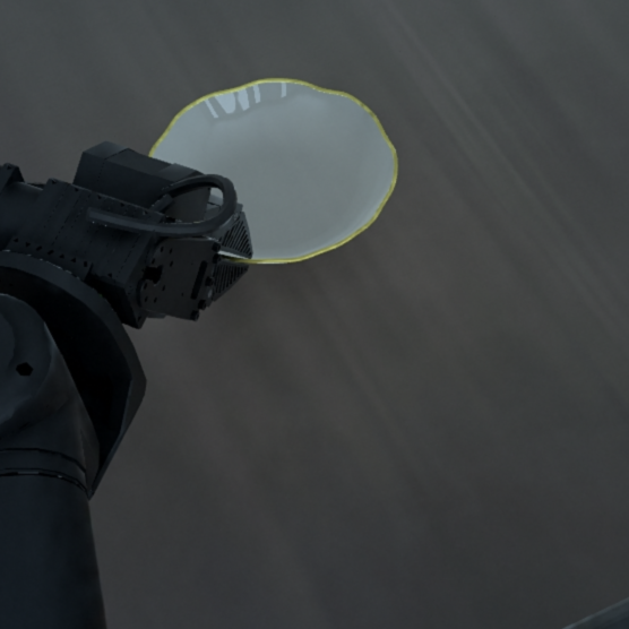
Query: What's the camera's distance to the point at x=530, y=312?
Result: 112.5 cm
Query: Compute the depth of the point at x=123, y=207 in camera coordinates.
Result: 84.0 cm
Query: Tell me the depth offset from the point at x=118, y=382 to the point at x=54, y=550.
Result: -11.8 cm
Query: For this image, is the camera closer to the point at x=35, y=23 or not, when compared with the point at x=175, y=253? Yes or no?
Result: No
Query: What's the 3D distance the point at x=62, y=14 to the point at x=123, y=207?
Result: 49.8 cm
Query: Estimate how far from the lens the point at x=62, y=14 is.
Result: 130.1 cm
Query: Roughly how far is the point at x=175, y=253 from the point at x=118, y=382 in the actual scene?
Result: 6.9 cm
